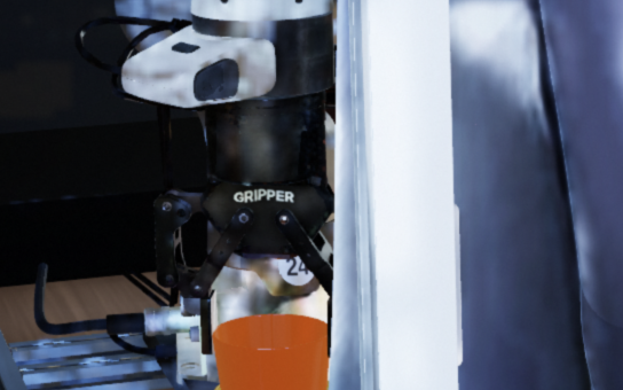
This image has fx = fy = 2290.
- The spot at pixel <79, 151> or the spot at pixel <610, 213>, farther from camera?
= spot at pixel <79, 151>
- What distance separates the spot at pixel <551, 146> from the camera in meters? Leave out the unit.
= 1.11
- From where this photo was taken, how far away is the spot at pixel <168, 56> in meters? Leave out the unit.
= 1.38
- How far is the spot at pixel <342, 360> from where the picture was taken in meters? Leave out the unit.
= 1.13
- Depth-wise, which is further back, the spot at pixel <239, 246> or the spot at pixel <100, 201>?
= spot at pixel <100, 201>
